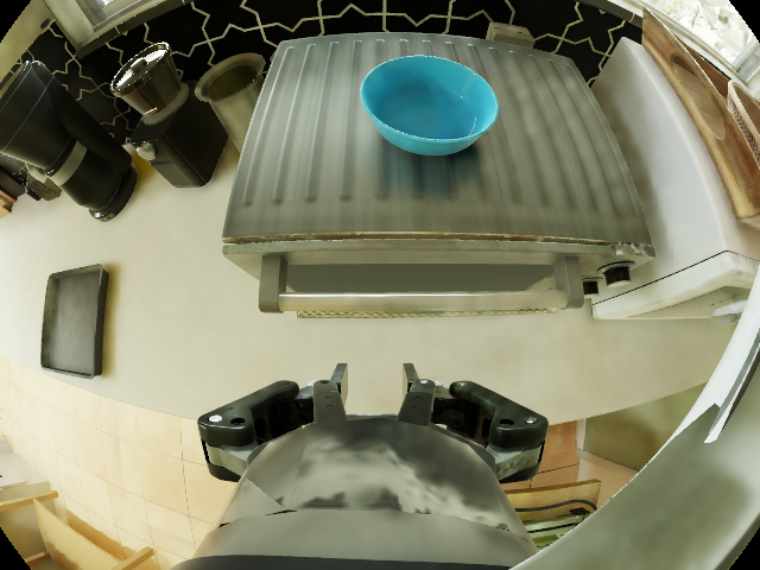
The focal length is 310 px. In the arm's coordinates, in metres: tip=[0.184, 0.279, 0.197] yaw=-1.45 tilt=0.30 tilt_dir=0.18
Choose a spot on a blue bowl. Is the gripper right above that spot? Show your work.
Blue bowl: at (410, 113)
Spot straight below the gripper: (381, 368)
Error right in the image ~ 0.032 m
Error up in the image ~ 0.228 m
Image right, in the arm's axes = (cos(yaw), sin(yaw)) = (cos(-1.45), sin(-1.45)) = (0.121, -0.993)
Image up, in the arm's axes = (-sin(yaw), cos(yaw)) = (0.993, 0.121)
Move = error right * image right + error up * image up = 0.032 * (0.121, -0.993) + 0.228 * (0.993, 0.121) = (0.230, -0.004) m
New position = tip + move = (0.184, 0.279) + (0.230, -0.004) = (0.414, 0.275) m
Length of the move = sqrt(0.230**2 + (-0.004)**2) = 0.230 m
Lined up (within 0.02 m)? 0.230 >= 0.02, so no
